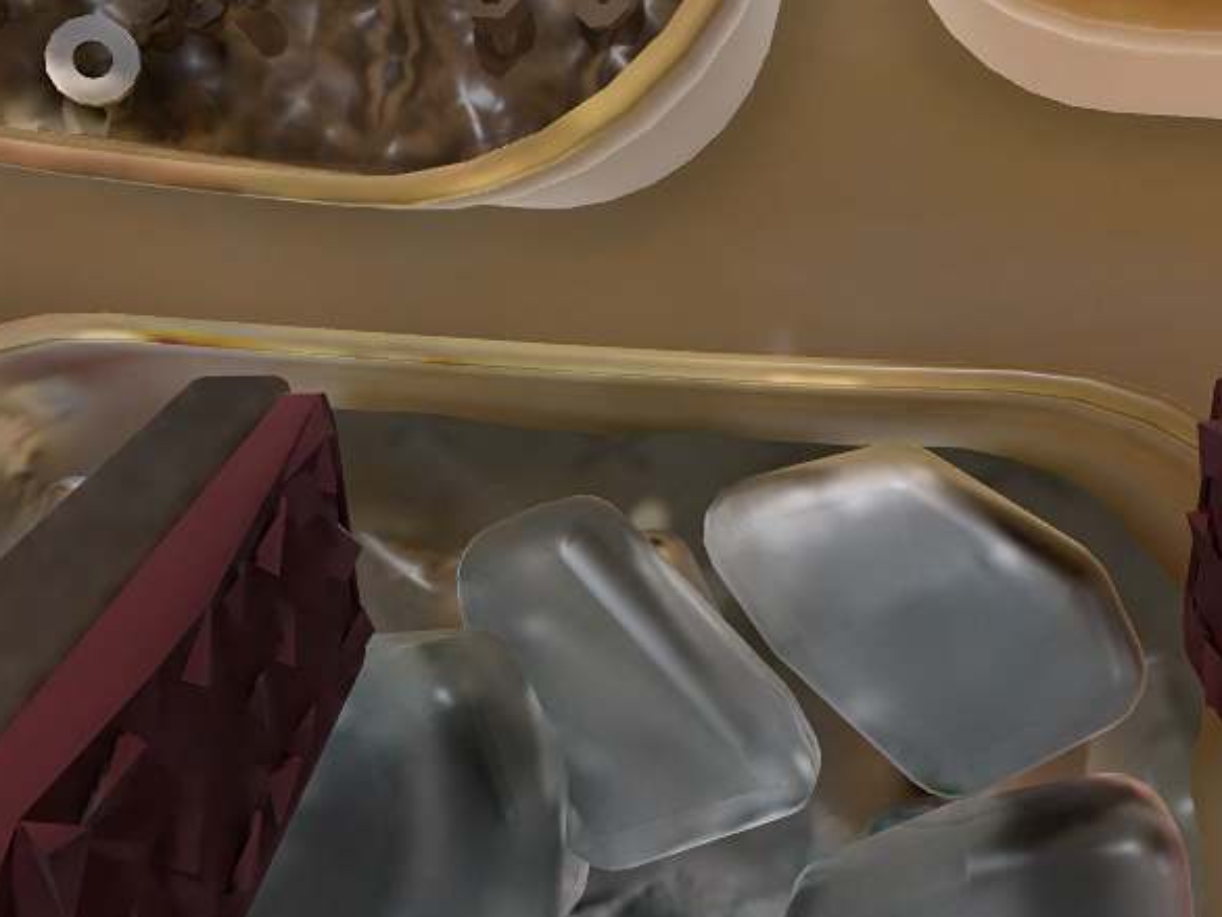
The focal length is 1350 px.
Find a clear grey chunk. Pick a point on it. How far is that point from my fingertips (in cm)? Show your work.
Where the fingertips would meet: pixel (769, 520), depth ≈ 7.4 cm
Clear grey chunk: pixel (844, 588), depth ≈ 12.7 cm
Ahead = object depth - fingertip depth = 12.7 - 7.4 = 5.3 cm
Right of the fingertips ≈ 0.9 cm
Down from the fingertips ≈ 1.1 cm
Distance = √(ahead² + right² + down²) = √(5.3² + 0.9² + 1.1²) = 5.5 cm
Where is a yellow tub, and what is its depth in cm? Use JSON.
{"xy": [1147, 32], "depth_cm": 12.4}
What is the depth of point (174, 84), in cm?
18.8
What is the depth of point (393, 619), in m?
0.17
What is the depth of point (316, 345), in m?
0.13
